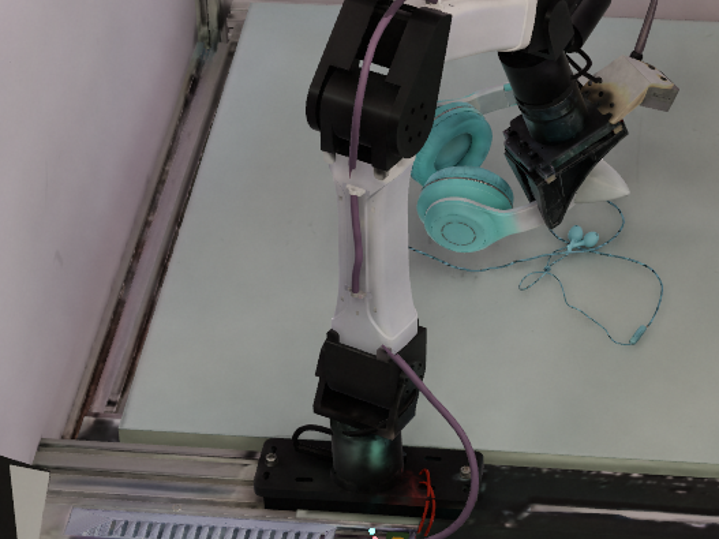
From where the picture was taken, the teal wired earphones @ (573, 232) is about 4.06 m away.
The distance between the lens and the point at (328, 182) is 4.17 m.
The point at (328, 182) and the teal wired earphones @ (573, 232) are 0.26 m apart.
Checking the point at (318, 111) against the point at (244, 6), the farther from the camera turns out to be the point at (244, 6).
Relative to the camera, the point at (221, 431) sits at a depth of 3.87 m.
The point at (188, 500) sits 3.81 m from the camera.
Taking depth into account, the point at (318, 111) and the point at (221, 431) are 0.42 m apart.
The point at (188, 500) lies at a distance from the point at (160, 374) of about 0.18 m.
